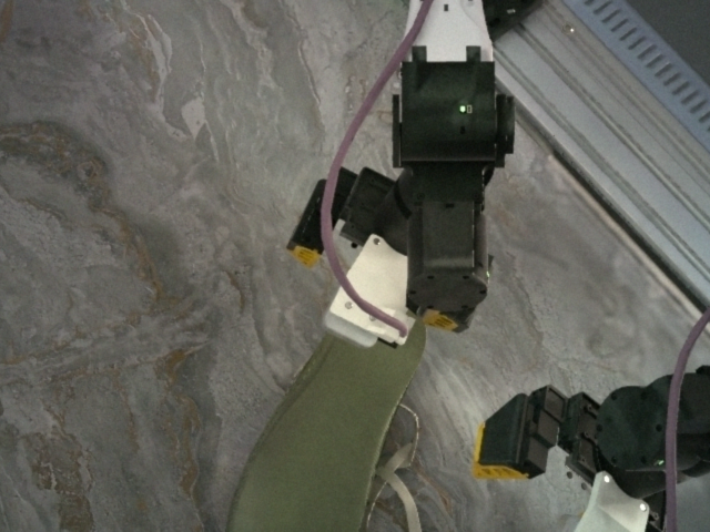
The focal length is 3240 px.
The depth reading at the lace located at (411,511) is 2.53 m.
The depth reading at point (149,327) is 2.62 m.
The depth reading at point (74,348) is 2.61 m.
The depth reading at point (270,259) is 2.64 m.
